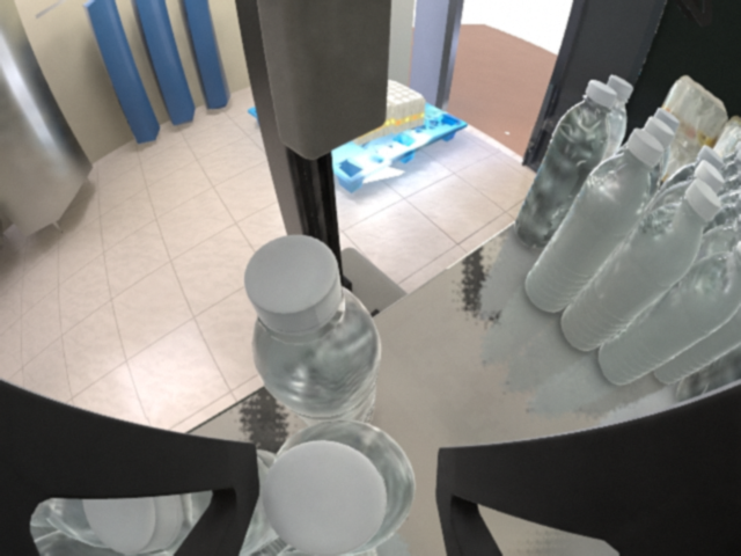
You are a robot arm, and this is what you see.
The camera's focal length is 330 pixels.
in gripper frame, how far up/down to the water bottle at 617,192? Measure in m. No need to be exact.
Up 0.12 m.
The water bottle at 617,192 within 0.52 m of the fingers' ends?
Yes.
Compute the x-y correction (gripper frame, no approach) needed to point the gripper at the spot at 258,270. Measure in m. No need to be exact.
Left 0.03 m / up 0.05 m.
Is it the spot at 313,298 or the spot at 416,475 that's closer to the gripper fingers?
The spot at 313,298.
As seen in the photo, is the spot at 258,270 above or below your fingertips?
Above.
